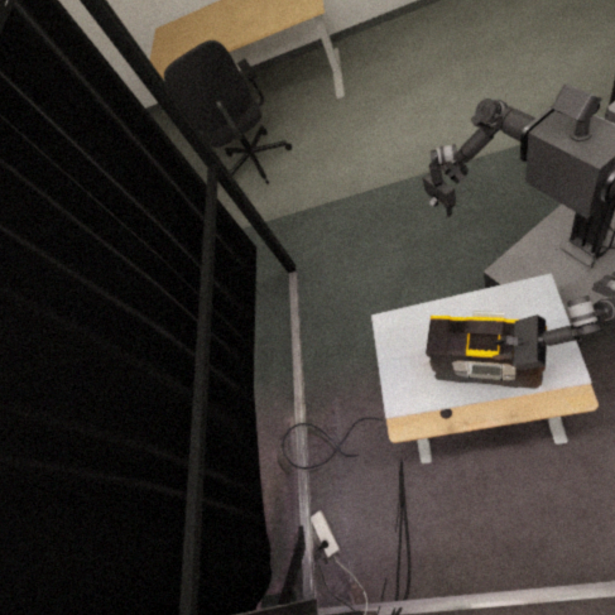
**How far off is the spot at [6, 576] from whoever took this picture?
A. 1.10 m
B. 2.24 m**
A. 1.10 m

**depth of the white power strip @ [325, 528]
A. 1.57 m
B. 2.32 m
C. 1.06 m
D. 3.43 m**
B. 2.32 m

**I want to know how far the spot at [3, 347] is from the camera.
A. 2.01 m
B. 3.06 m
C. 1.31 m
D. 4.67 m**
C. 1.31 m

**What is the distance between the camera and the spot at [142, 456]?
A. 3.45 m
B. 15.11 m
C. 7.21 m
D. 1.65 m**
D. 1.65 m

